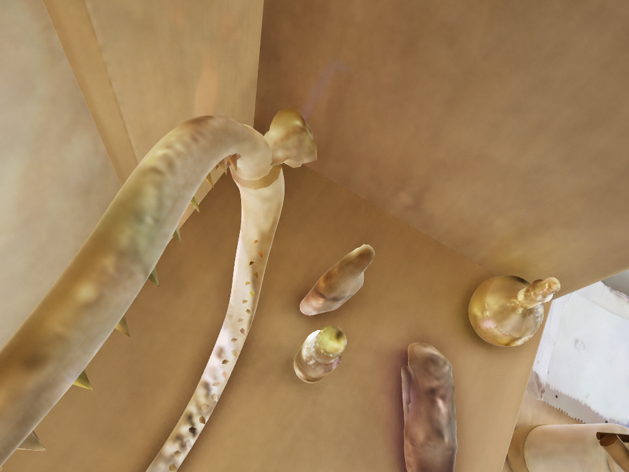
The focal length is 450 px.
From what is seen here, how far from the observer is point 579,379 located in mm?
780

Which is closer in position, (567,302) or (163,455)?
(163,455)

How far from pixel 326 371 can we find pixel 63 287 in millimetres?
160

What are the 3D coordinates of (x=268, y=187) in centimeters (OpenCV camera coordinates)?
(-1.8, -1.9, 17.5)

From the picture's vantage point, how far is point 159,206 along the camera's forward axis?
8.4 cm

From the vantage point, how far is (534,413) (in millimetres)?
763

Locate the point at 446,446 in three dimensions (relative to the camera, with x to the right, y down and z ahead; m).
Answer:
(0.065, 0.104, 0.220)

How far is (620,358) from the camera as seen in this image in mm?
813

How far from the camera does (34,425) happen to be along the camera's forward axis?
69mm

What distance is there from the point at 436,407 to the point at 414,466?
32 mm

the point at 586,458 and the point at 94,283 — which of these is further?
the point at 586,458

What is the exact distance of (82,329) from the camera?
0.237ft

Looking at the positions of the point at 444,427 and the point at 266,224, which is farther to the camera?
the point at 444,427

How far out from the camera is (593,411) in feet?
2.496

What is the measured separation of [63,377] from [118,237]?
24mm

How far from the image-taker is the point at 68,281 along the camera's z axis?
0.074m
